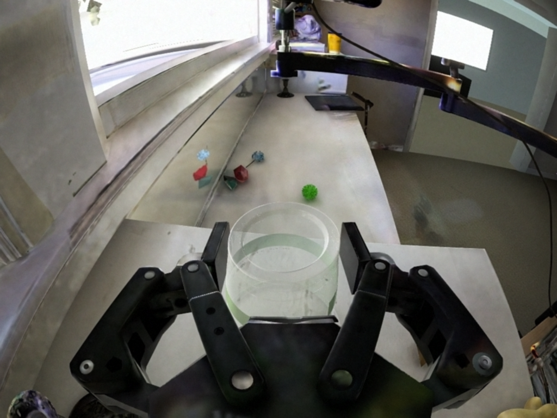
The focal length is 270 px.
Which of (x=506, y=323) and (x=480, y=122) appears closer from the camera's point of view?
(x=506, y=323)

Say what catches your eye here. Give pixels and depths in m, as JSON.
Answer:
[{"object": "dark flat panel", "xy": [336, 101], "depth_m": 1.236}]

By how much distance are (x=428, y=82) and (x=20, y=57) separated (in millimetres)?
447

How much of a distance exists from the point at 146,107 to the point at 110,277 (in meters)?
0.291

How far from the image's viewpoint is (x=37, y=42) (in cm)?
12.0

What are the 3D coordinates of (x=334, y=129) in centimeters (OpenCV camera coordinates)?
(21.7, -31.0, 98.9)

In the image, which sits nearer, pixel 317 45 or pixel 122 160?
pixel 122 160

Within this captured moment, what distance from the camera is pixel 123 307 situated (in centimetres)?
8.1

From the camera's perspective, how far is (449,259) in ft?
0.799

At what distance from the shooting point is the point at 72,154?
0.196 metres

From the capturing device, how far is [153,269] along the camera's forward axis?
101mm

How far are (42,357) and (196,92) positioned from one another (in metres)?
0.457

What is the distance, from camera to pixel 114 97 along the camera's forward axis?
29.9 centimetres

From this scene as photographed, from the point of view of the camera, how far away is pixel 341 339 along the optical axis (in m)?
0.067

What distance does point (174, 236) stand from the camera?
0.884 ft

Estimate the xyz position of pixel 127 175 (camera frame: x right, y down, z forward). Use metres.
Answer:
(-0.158, -0.035, 0.245)

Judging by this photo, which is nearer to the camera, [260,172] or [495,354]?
[495,354]

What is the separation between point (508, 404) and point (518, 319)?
177.0 cm
